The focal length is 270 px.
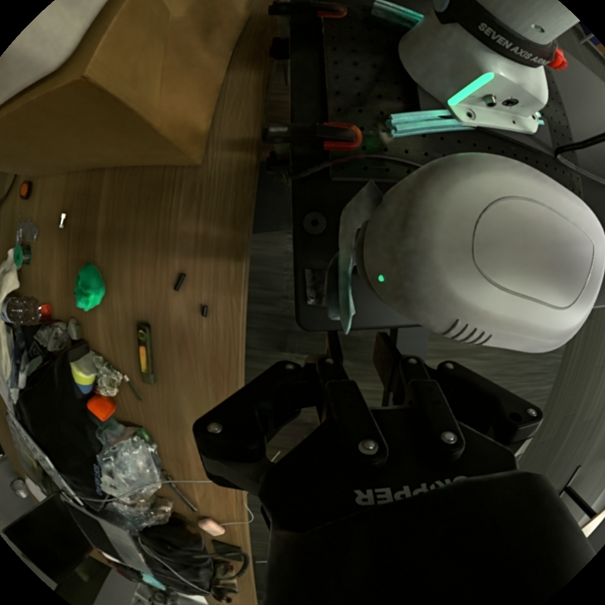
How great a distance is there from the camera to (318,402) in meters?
0.12

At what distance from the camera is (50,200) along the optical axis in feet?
1.16

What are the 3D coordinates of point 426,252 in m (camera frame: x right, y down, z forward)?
(0.046, -0.018, 0.090)

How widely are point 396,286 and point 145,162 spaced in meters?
0.42

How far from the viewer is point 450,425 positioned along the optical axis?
0.228 ft

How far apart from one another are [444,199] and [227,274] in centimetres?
33.3

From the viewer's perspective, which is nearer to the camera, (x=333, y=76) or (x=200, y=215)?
(x=333, y=76)

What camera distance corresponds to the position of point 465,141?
0.25 meters

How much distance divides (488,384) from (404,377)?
0.04 m

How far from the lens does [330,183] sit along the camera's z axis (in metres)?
0.28

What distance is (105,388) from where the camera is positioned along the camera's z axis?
391 mm

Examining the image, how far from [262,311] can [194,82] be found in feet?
3.00

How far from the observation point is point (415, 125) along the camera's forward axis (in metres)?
0.23

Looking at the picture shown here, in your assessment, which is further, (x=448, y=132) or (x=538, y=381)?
(x=538, y=381)

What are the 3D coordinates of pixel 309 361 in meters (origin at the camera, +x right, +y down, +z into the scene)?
(0.003, 0.029, 0.130)

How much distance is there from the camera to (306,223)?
281mm

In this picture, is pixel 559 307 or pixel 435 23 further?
pixel 435 23
